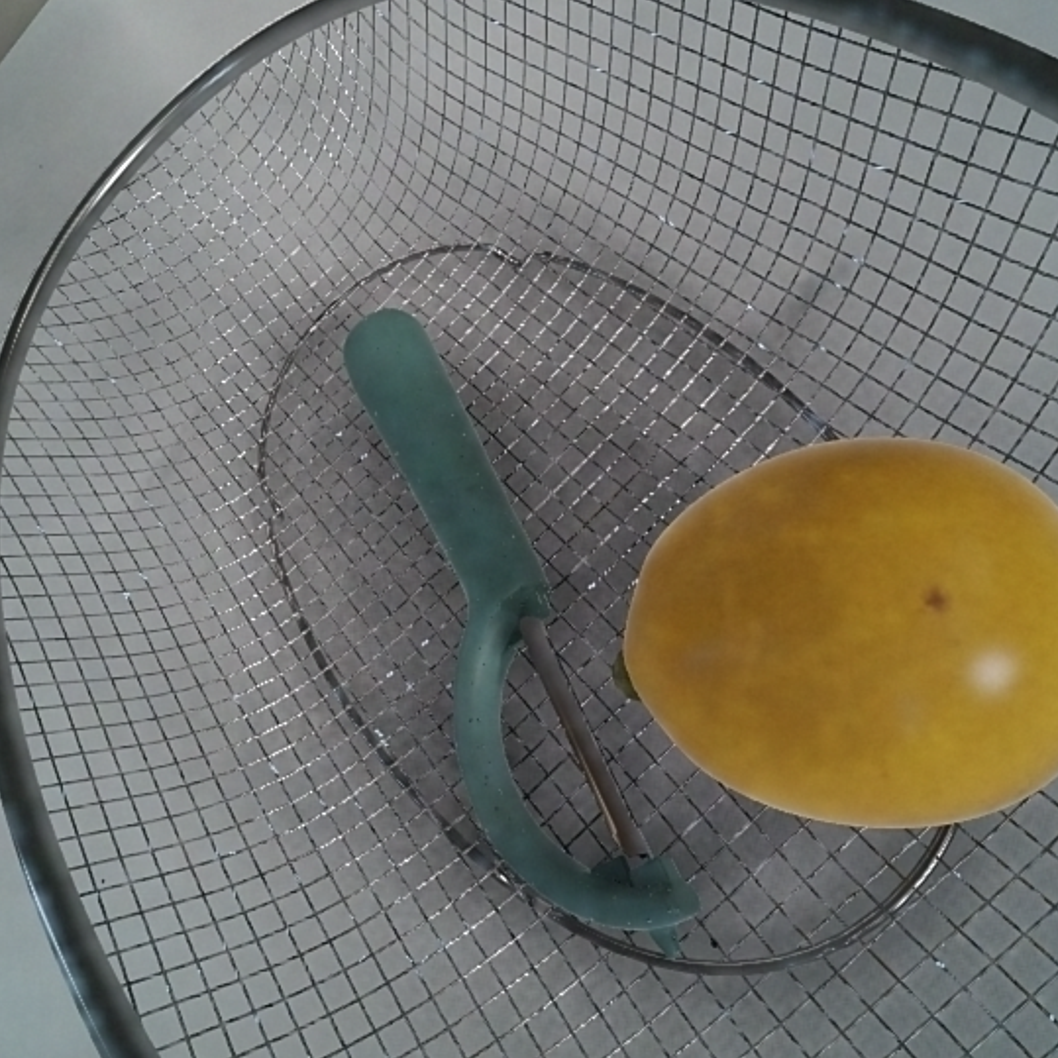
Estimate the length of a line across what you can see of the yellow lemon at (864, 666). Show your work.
Physical span ~ 5.4 cm
Endpoints: (819, 820), (932, 441)
Span in pixels = sqrt((932 - 819)**2 + (820 - 441)**2) = 395 px
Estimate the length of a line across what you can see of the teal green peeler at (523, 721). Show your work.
Physical span ~ 14.9 cm
Endpoints: (343, 343), (622, 928)
Span in pixels = sqrt((622 - 343)**2 + (928 - 343)**2) = 648 px
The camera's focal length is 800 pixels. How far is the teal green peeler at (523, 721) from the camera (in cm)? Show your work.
Distance from the camera = focal length * physical span / span in pixels = 800 * 14.9 / 648 = 18.4 cm
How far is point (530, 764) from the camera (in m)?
0.183
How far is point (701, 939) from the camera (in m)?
0.155
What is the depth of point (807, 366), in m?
0.190
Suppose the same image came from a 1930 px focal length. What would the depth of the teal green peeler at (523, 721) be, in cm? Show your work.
Distance from the camera = focal length * physical span / span in pixels = 1930 * 14.9 / 648 = 44.4 cm
